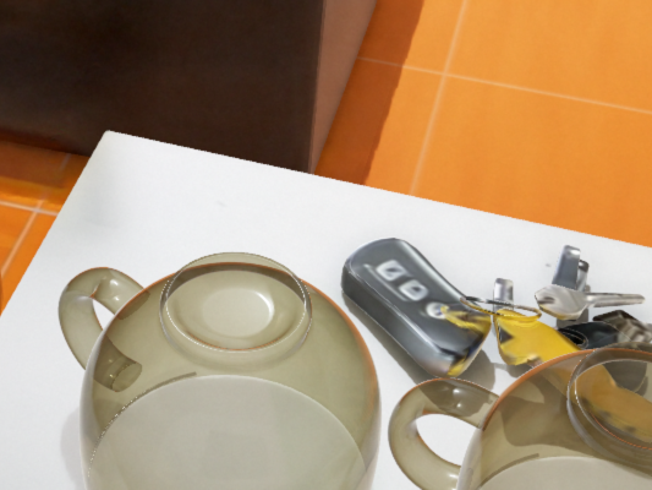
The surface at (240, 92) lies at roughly 1.65 m from the camera.
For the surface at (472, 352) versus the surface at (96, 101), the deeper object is the surface at (96, 101).
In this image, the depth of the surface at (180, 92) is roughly 1.66 m.
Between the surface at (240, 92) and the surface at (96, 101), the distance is 0.17 m.
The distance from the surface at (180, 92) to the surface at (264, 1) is 0.17 m.
